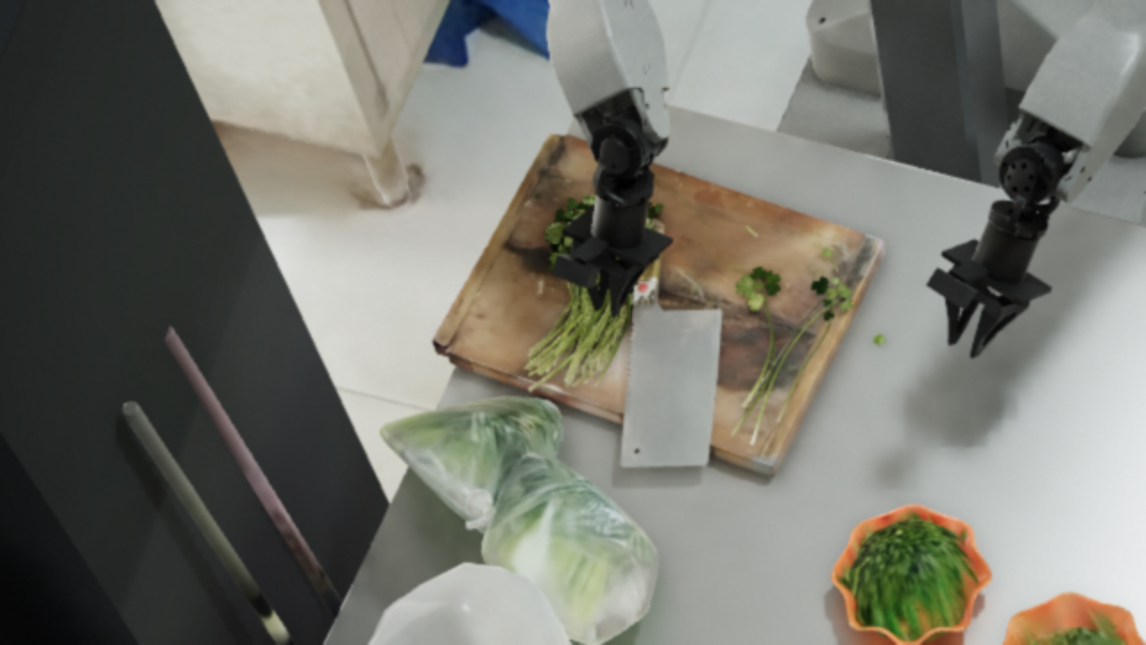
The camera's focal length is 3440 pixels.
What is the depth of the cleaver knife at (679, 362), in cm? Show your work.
True size: about 9.7 cm
Opposite edges: (630, 359), (717, 365)
Size in pixels = sqrt((717 - 630)^2 + (365 - 359)^2) = 87 px
Depth = focal length * true size / size in pixels = 3440 * 9.7 / 87 = 383.5 cm
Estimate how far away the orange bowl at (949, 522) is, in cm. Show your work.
True size: about 14.8 cm
Opposite edges: (845, 600), (979, 551)
Size in pixels = sqrt((979 - 845)^2 + (600 - 551)^2) = 143 px
Depth = focal length * true size / size in pixels = 3440 * 14.8 / 143 = 356.0 cm
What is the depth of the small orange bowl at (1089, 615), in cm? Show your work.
True size: about 12.3 cm
Opposite edges: (1012, 618), (1133, 618)
Size in pixels = 1133 - 1012 = 121 px
Depth = focal length * true size / size in pixels = 3440 * 12.3 / 121 = 349.7 cm
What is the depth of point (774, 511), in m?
3.675
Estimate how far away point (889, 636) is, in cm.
353.7
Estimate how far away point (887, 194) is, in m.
3.853
